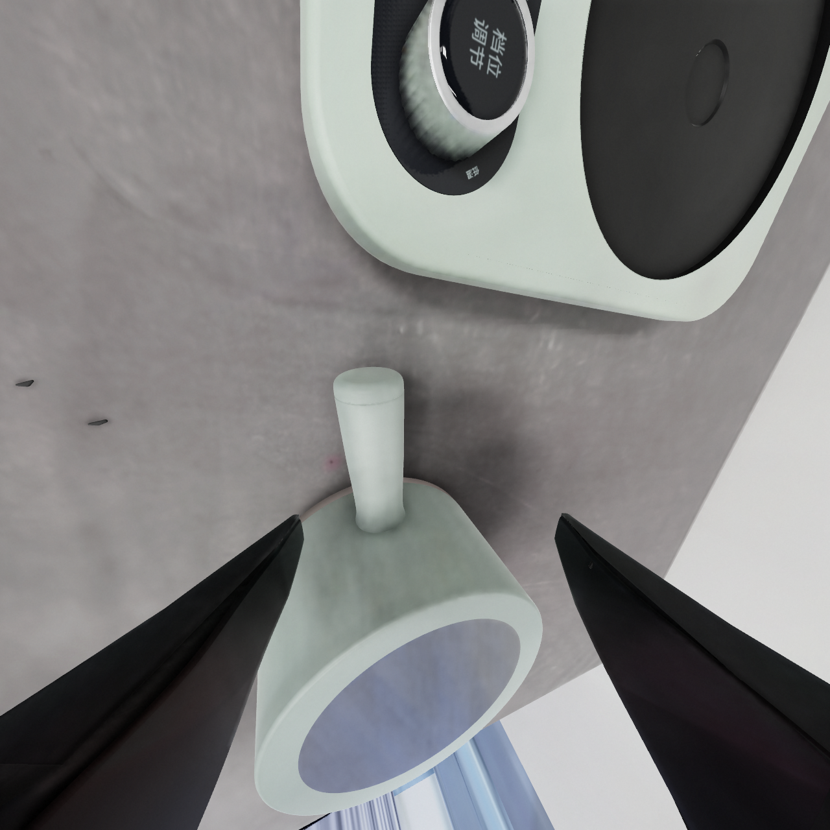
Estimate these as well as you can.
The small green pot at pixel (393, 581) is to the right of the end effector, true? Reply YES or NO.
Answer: NO
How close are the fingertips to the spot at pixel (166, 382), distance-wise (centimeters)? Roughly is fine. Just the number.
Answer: 14
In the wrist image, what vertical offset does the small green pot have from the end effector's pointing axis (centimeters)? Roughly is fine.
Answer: down 5
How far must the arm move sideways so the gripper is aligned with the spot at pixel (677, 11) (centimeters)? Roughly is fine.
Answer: right 10
